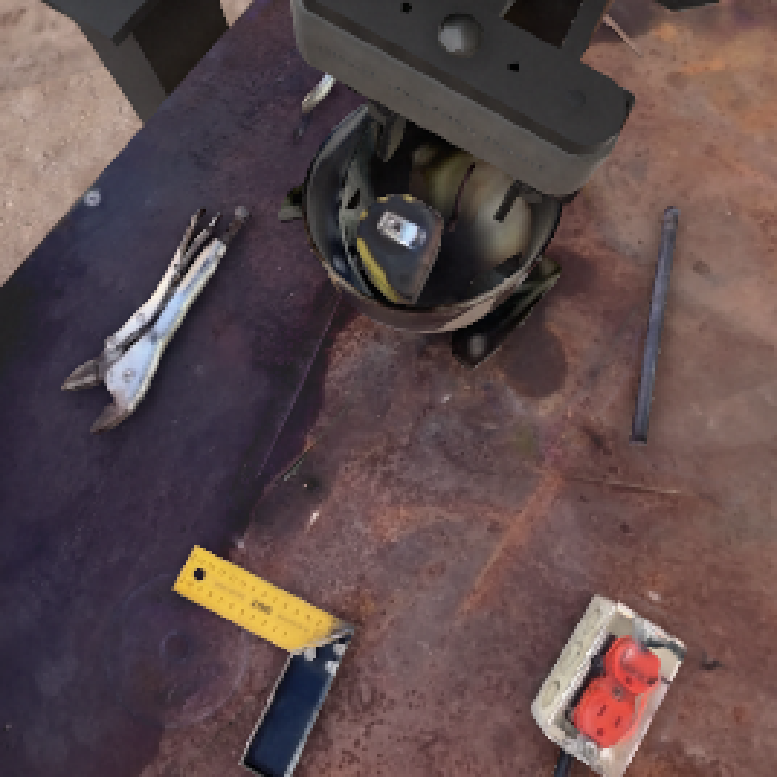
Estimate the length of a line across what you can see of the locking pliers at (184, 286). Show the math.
True span ≈ 19.9 cm
Edges: (107, 385), (245, 209)
Span in pixels = √((245 − 107)² + (385 − 209)²) = 224 px
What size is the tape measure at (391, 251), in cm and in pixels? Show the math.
True span ≈ 7.8 cm
Edges: (376, 289), (413, 197)
Span in pixels = √((413 − 376)² + (289 − 197)²) = 99 px
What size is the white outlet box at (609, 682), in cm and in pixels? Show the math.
True span ≈ 10.3 cm
Edges: (569, 753), (646, 619)
Span in pixels = √((646 − 569)² + (753 − 619)²) = 155 px
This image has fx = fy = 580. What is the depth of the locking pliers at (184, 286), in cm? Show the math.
Depth = focal length × true span ÷ span in pixels = 580 × 19.9 ÷ 224 = 51.5 cm
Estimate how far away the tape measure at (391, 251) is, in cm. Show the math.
Depth = focal length × true span ÷ span in pixels = 580 × 7.8 ÷ 99 = 45.7 cm
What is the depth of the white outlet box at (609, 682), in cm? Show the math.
Depth = focal length × true span ÷ span in pixels = 580 × 10.3 ÷ 155 = 38.5 cm
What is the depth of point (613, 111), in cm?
18.7
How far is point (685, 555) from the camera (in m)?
0.46
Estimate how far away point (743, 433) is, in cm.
48.1
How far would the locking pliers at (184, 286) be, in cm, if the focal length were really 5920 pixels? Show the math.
Depth = focal length × true span ÷ span in pixels = 5920 × 19.9 ÷ 224 = 525.9 cm
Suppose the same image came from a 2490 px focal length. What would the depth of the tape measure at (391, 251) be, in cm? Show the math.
Depth = focal length × true span ÷ span in pixels = 2490 × 7.8 ÷ 99 = 196.2 cm
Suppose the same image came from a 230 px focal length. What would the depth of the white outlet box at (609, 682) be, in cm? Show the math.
Depth = focal length × true span ÷ span in pixels = 230 × 10.3 ÷ 155 = 15.3 cm
